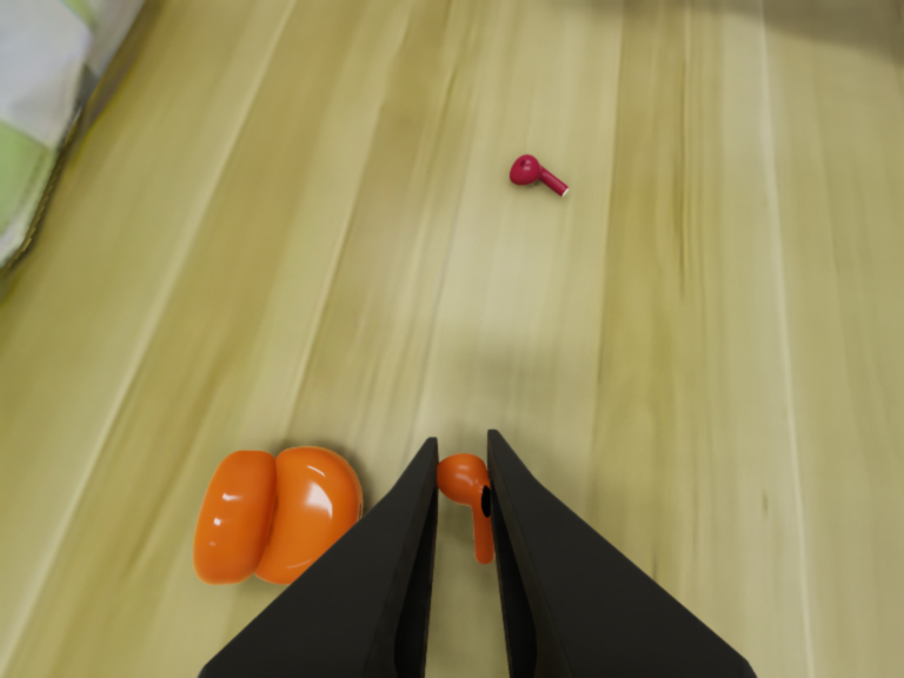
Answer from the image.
Query: The magenta earbud at (527, 164), left of the hand or right of it?
Result: right
Query: How far does the hand need to go straight ahead to be even with the magenta earbud at (527, 164)? Answer in centimetres.
Result: 11.9cm
